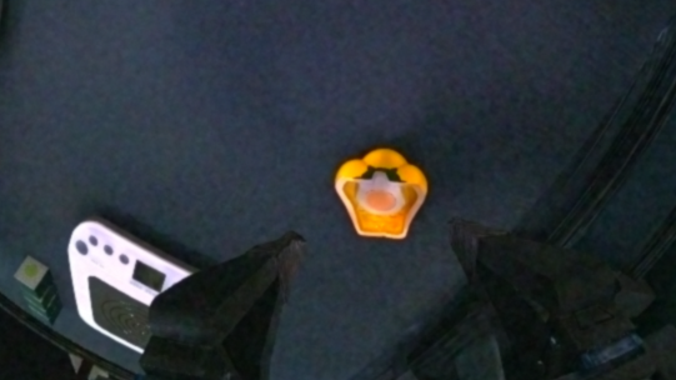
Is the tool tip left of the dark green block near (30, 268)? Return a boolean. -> False
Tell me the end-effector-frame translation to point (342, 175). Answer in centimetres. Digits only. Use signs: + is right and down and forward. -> [-1.6, -1.2, 3.4]
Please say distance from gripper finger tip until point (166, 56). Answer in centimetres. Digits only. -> 14.7
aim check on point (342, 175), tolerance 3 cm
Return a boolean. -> True
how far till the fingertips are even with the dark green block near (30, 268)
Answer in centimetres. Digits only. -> 4.9
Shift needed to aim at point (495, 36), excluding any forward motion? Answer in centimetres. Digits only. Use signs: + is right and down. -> [6.7, -8.3]
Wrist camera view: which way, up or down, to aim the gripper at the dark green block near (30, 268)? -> down
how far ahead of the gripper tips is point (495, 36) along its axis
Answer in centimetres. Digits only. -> 5.1
